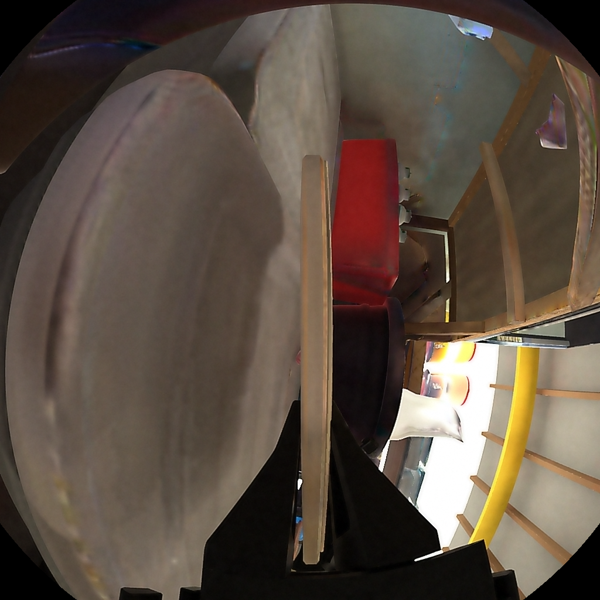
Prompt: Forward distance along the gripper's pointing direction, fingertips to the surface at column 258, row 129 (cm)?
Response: 13.1 cm

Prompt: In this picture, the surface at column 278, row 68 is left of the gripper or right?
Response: Left

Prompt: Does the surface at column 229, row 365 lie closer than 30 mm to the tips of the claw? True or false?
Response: False

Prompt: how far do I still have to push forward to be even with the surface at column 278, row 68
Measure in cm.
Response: 14.7 cm

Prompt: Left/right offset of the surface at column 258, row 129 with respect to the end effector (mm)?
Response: 36 mm left

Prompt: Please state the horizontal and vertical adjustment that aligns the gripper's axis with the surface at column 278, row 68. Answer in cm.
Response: 2.3 cm left, 18.1 cm up

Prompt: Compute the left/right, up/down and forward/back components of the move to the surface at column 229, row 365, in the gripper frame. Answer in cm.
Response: 4.9 cm left, 1.0 cm down, 3.7 cm forward

